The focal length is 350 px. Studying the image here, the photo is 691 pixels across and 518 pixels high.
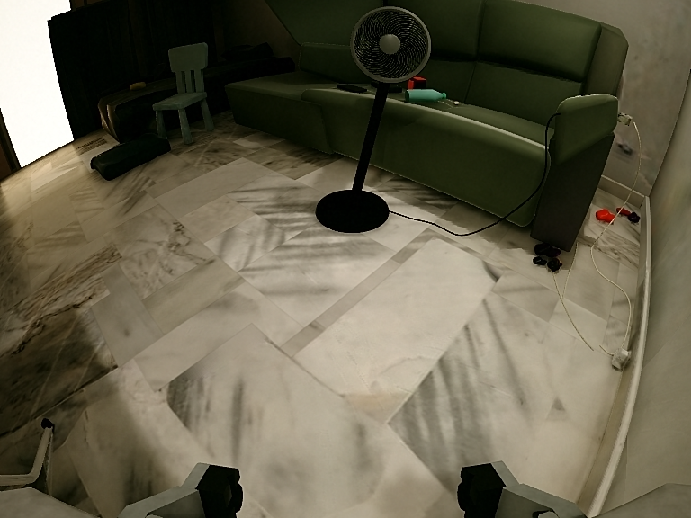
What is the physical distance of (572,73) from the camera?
1239 mm

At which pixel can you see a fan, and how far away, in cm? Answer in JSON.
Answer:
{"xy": [353, 209], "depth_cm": 135.4}

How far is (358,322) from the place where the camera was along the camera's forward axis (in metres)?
0.972

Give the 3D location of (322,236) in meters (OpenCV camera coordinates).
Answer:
(-0.084, -0.084, 1.279)

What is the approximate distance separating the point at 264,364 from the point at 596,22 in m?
2.029

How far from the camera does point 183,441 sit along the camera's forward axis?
0.687m

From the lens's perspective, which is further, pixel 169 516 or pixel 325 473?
pixel 325 473

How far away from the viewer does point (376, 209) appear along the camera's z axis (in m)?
1.367

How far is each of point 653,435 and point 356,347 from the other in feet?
2.500

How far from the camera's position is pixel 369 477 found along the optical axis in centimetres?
64.0

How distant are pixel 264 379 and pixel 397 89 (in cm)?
155.2

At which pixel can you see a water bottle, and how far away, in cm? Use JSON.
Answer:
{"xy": [416, 97], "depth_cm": 149.1}

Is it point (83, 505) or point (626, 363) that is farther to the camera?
point (626, 363)

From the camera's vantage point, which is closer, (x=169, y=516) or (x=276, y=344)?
(x=169, y=516)

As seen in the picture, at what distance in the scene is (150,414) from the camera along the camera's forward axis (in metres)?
0.731

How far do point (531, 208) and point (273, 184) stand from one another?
1.121 m

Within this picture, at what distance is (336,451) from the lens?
0.688 m

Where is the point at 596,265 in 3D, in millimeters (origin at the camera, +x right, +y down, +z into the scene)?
(991, 27, 1133)

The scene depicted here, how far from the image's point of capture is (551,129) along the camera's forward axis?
1352mm
